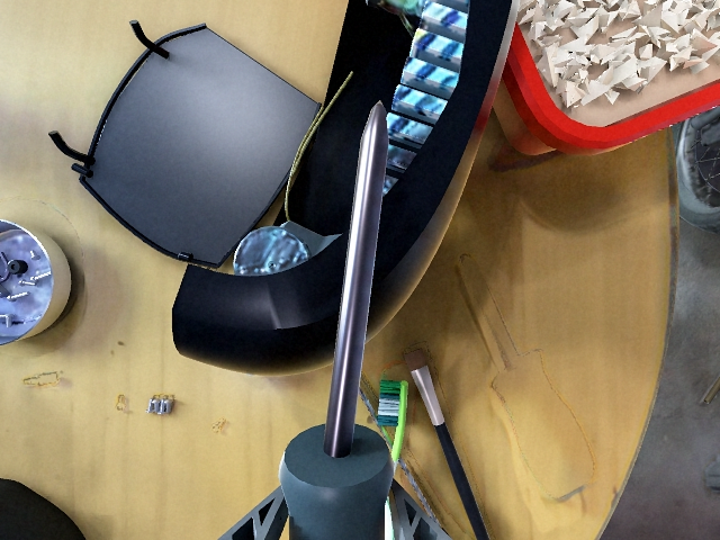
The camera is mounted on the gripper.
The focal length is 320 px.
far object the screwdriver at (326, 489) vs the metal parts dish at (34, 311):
metal parts dish
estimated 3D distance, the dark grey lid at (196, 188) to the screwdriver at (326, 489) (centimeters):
22.7
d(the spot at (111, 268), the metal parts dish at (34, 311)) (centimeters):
6.3
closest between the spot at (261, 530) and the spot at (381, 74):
spot at (261, 530)
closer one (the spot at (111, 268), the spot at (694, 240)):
spot at (111, 268)
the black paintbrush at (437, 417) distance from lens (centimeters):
23.3
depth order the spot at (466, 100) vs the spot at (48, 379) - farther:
spot at (48, 379)
